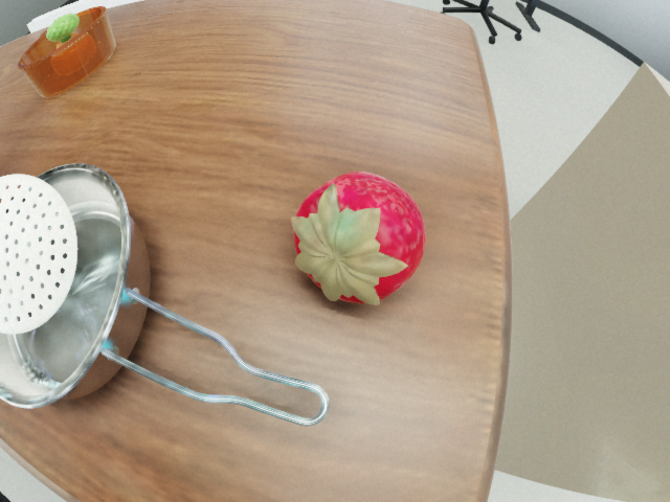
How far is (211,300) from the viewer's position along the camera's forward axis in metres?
0.11

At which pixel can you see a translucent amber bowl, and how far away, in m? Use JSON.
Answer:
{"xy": [88, 58], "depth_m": 0.156}

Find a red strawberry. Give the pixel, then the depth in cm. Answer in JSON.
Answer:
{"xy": [372, 259], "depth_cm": 8.2}

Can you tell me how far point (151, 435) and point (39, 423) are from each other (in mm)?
61

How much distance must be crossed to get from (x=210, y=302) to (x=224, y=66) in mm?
147

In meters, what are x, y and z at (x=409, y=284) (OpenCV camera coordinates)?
(0.028, 0.013, 0.116)

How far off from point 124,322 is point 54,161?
132mm

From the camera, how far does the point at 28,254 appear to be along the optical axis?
0.08 meters

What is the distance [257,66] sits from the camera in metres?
0.17

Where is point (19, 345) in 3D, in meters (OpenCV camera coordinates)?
(-0.142, 0.043, 0.090)

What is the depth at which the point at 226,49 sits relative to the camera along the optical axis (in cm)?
17.7

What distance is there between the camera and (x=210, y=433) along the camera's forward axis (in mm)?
90

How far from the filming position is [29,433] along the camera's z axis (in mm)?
76

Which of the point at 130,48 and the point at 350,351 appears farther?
the point at 130,48

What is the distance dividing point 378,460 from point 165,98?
204mm

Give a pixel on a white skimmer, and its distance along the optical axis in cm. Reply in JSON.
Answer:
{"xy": [56, 266], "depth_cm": 8.5}

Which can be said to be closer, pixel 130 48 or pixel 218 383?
pixel 218 383

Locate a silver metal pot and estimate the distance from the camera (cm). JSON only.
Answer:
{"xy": [80, 355], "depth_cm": 9.4}

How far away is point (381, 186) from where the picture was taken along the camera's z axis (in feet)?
0.28

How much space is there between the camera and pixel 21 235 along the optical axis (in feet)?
0.25

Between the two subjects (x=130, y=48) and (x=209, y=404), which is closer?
(x=209, y=404)
